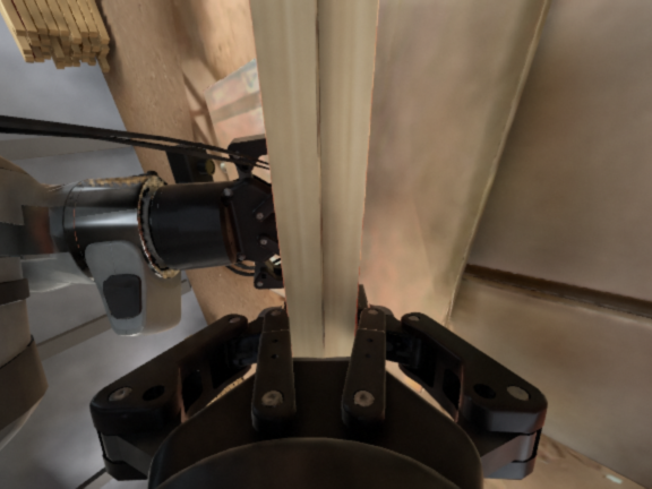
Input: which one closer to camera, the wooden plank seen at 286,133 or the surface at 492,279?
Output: wooden plank seen at 286,133
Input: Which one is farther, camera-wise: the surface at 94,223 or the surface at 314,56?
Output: surface at 94,223
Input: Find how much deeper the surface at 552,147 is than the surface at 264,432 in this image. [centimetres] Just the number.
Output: 7.9
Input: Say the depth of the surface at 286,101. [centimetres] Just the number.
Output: 7.8
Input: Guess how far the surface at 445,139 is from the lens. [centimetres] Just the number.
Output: 17.1
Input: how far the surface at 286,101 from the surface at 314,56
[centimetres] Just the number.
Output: 1.4
